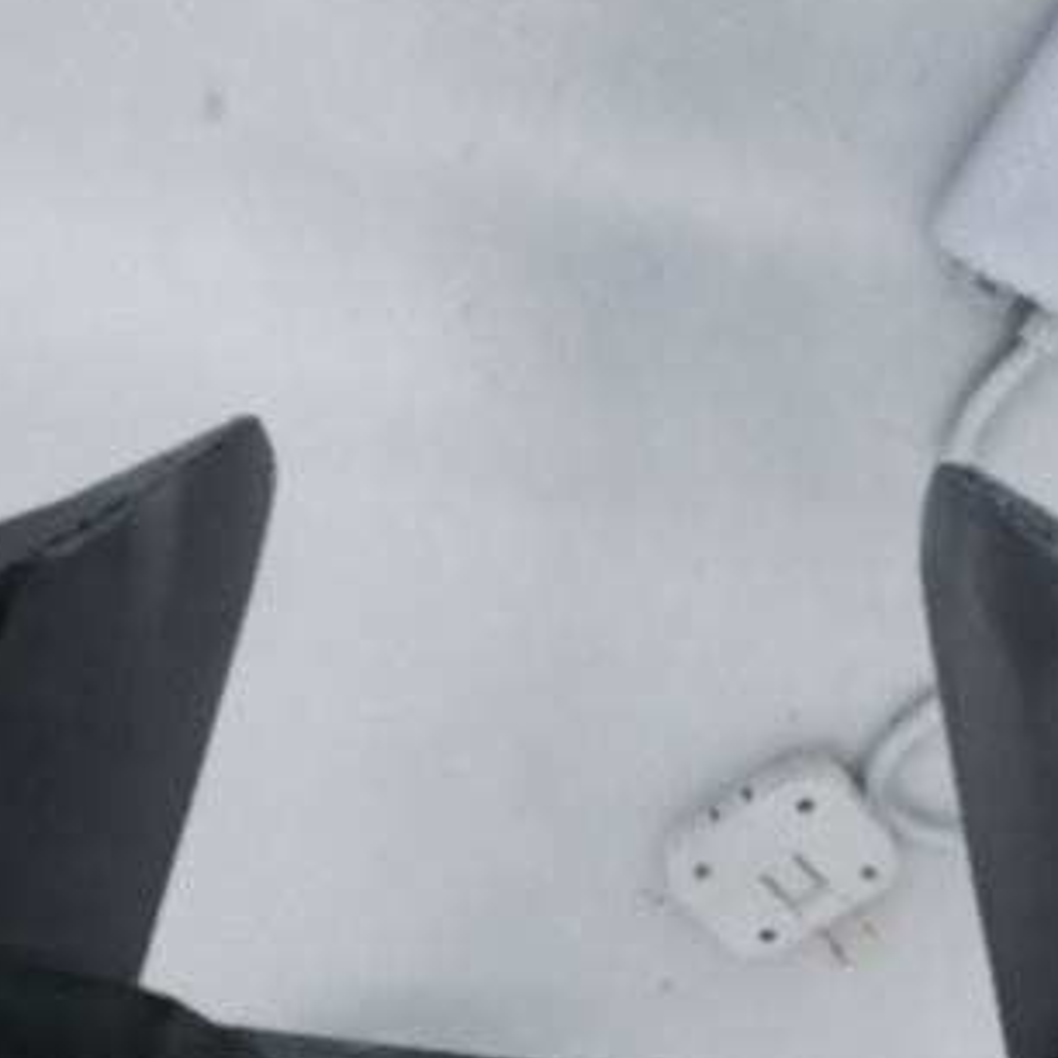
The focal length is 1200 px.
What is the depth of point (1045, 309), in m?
0.31
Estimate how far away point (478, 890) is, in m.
0.40
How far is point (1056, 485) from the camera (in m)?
0.35
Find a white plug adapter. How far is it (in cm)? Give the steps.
Pixel: (828, 855)
Endpoints: (709, 928), (877, 815)
Size in pixels = sqrt((877 - 709)^2 + (928 - 815)^2) = 202 px
Real size: about 6.7 cm
Depth = focal length * real size / size in pixels = 1200 * 6.7 / 202 = 39.8 cm
